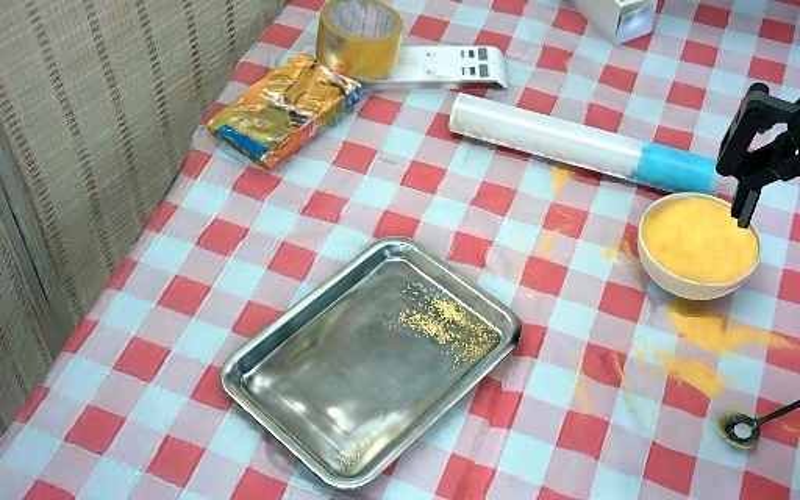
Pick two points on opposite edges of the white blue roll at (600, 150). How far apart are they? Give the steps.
Physical span ≈ 29.0 cm
Edges: (451, 111), (719, 182)
Span in pixels = √((719 - 451)² + (182 - 111)²) = 277 px
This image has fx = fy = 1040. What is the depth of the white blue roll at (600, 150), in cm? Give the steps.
Depth = focal length × physical span / span in pixels = 1040 × 29.0 / 277 = 108.9 cm
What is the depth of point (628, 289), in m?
1.021
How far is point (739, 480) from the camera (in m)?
0.888
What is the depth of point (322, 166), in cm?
112.1
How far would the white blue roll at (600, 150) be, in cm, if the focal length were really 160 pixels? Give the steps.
Depth = focal length × physical span / span in pixels = 160 × 29.0 / 277 = 16.8 cm
